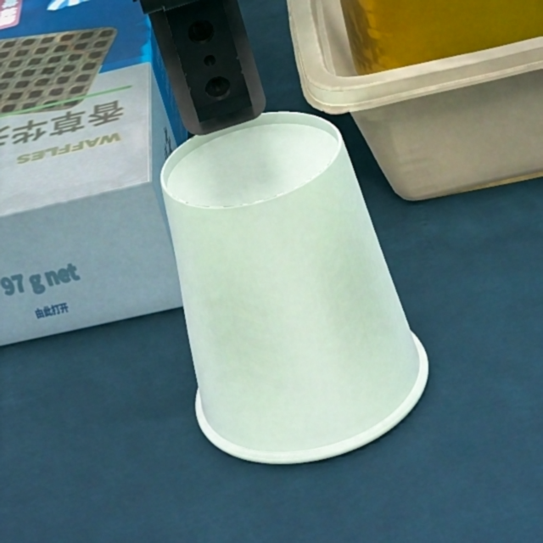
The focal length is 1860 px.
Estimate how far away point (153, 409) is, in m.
0.59
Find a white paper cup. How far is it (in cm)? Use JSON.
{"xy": [280, 381], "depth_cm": 54.1}
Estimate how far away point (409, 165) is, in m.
0.65
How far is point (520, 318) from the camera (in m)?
0.59
